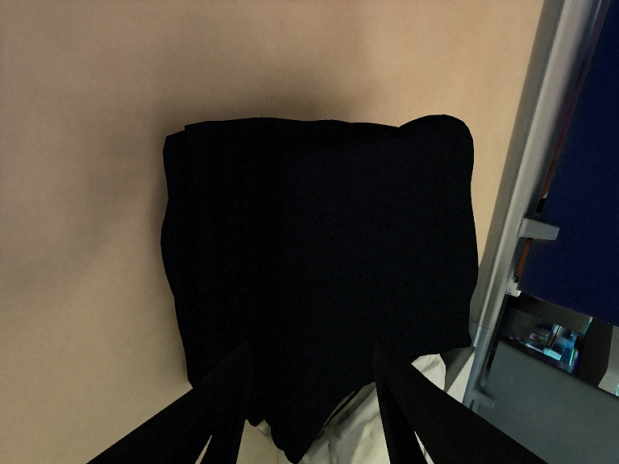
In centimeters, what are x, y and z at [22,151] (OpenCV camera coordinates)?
(-11.7, -3.3, 11.0)

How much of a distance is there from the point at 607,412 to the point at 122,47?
3.661 feet

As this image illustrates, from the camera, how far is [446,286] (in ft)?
0.595

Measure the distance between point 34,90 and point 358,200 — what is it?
0.453 ft

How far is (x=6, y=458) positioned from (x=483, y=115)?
2.071ft

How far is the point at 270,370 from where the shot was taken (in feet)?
0.426

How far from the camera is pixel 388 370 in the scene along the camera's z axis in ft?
0.284

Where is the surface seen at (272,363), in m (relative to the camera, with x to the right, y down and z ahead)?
(-0.017, 0.062, 0.128)

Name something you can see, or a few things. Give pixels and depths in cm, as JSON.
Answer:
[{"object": "folded black towel", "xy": [343, 213], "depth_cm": 11.1}]

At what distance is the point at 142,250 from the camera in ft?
0.495

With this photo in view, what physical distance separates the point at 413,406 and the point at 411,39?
31.4cm

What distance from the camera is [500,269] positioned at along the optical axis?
2.350 feet

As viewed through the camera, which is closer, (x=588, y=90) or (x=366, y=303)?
(x=366, y=303)

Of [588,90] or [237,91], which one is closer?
[237,91]

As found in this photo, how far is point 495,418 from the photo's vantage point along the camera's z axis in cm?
89.6

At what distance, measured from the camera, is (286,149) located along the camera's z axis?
0.288 ft

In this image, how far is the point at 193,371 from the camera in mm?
182

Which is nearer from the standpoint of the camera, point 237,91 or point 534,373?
point 237,91
